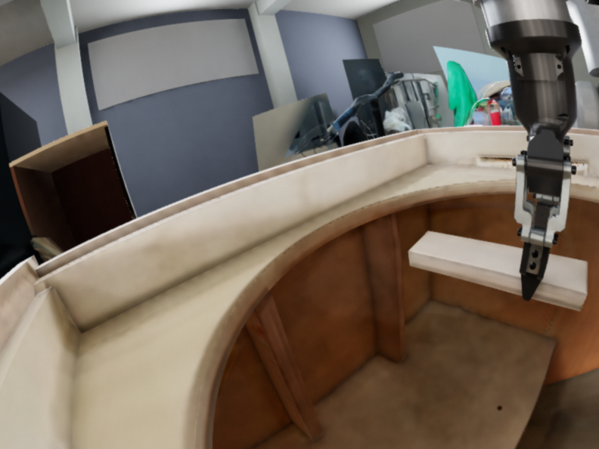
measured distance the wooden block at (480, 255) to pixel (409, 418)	0.27 m.
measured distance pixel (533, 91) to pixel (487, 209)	0.32 m.
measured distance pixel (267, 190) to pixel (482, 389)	0.42 m.
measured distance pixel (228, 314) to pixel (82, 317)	0.14 m.
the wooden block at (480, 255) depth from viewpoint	0.21 m.
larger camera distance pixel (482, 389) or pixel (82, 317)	Pixel (482, 389).
